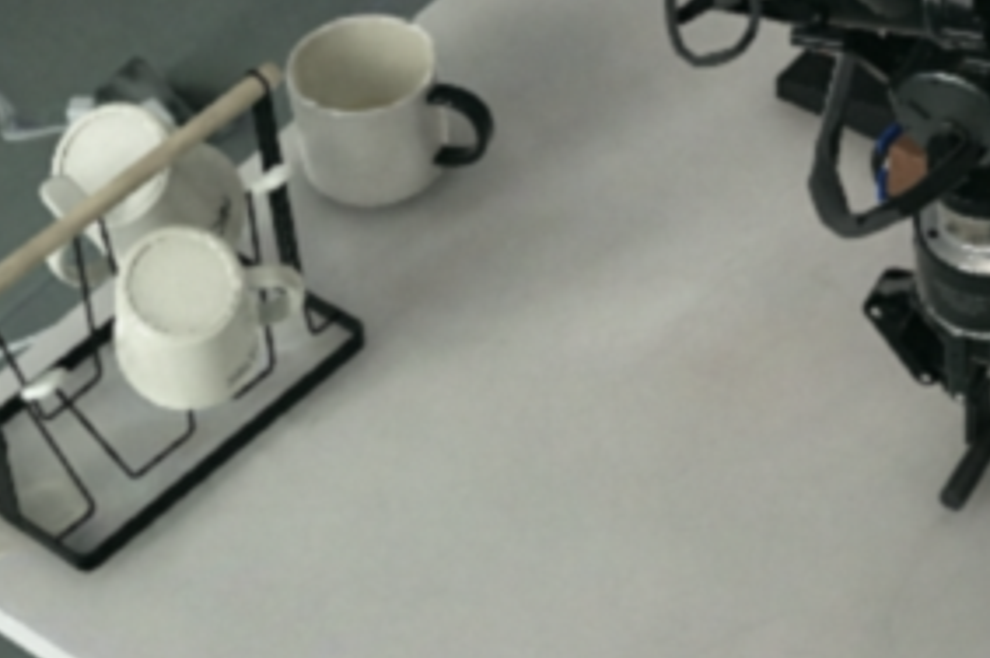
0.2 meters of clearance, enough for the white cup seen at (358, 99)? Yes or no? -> yes
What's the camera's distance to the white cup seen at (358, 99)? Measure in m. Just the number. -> 1.73
